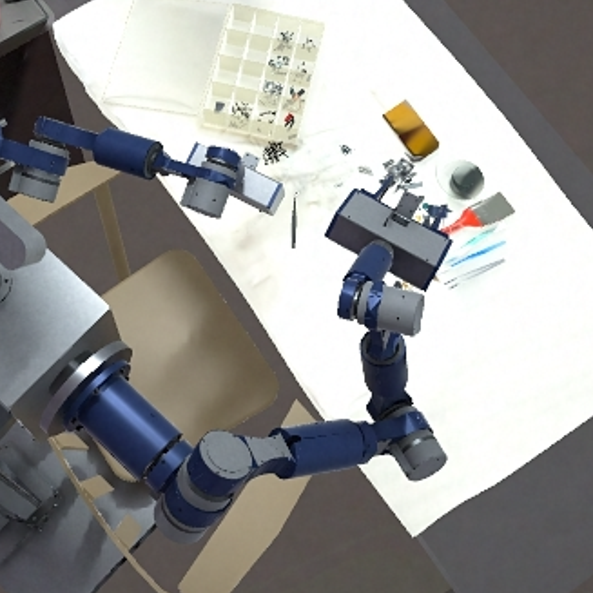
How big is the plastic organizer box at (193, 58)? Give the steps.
True size ≈ 38.6 cm
Endpoints: (118, 43), (311, 82)
Size in pixels = √((311 − 118)² + (82 − 43)²) = 197 px
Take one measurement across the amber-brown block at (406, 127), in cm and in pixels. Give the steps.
True size ≈ 11.2 cm
Endpoints: (392, 108), (427, 155)
Size in pixels = √((427 − 392)² + (155 − 108)²) = 59 px
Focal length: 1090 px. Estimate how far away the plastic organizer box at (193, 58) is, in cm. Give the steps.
Depth = focal length × true size ÷ size in pixels = 1090 × 38.6 ÷ 197 = 213.6 cm
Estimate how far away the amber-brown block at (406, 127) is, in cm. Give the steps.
Depth = focal length × true size ÷ size in pixels = 1090 × 11.2 ÷ 59 = 206.9 cm
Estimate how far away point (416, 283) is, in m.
1.443
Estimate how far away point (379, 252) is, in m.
1.401
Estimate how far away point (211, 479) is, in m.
1.317
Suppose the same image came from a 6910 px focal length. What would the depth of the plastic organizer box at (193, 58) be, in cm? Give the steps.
Depth = focal length × true size ÷ size in pixels = 6910 × 38.6 ÷ 197 = 1353.9 cm
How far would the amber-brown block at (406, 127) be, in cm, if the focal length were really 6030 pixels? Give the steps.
Depth = focal length × true size ÷ size in pixels = 6030 × 11.2 ÷ 59 = 1144.7 cm
